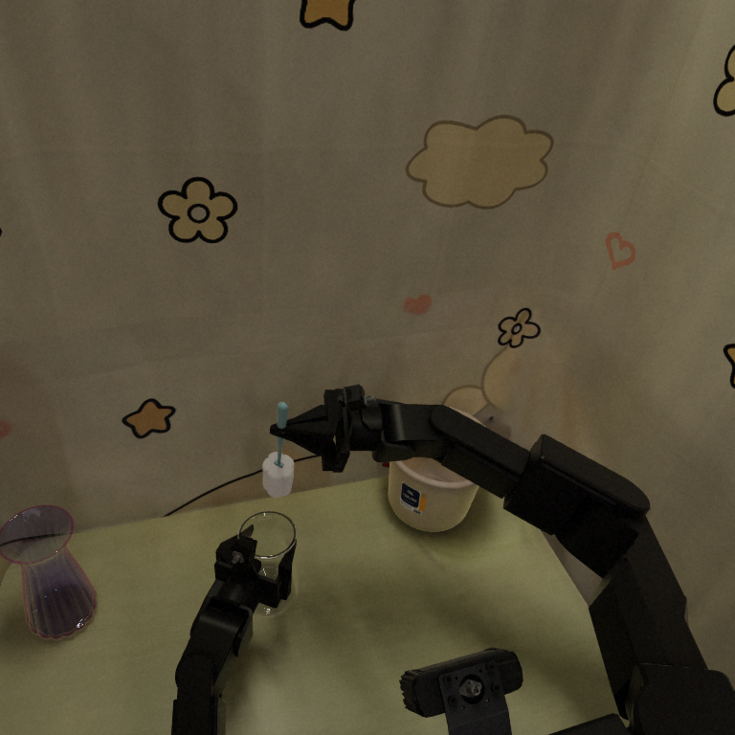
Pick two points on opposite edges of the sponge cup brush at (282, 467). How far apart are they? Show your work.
Actual size ≈ 4.7 cm
Endpoints: (262, 467), (293, 467)
Apparent size = 293 − 262 = 31 px
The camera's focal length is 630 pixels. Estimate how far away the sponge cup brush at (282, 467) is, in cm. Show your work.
Distance = focal length × actual size ÷ apparent size = 630 × 4.7 ÷ 31 = 95.5 cm
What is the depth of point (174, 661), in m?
1.009
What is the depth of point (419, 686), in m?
0.483
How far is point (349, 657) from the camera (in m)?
1.042
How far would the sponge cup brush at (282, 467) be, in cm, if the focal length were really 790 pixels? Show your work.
Distance = focal length × actual size ÷ apparent size = 790 × 4.7 ÷ 31 = 119.8 cm
